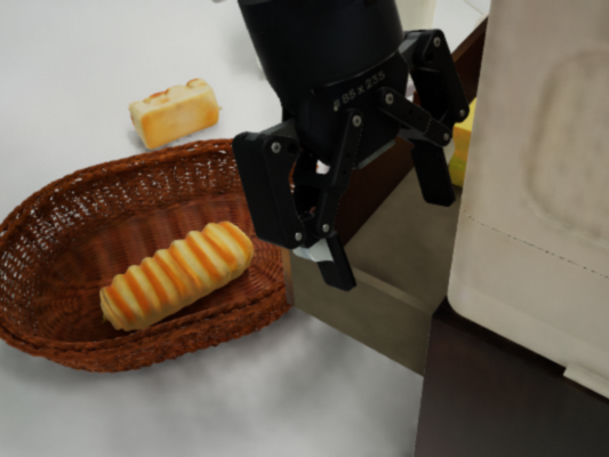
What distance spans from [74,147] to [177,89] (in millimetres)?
152

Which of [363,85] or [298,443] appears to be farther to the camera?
[298,443]

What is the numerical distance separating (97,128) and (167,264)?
31.8 centimetres

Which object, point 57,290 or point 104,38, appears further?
point 104,38

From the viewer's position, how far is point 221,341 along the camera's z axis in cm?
63.5

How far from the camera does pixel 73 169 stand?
834mm

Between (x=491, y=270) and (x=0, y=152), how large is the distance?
70.9 cm

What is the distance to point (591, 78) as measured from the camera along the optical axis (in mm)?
259

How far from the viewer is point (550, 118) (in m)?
0.28

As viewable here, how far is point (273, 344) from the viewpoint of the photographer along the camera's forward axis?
0.65m

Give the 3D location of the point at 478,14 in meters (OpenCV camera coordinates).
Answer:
(0.258, -0.318, 1.024)

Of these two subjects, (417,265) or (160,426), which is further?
(160,426)

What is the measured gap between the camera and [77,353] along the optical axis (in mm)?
566

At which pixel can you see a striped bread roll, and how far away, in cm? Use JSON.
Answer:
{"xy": [200, 255], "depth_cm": 66.0}

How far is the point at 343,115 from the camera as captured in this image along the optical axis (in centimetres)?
35.2

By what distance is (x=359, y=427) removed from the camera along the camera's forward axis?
583mm

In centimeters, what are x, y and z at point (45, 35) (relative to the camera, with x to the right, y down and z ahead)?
(-39.9, -29.6, 105.5)

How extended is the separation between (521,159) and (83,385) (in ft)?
1.55
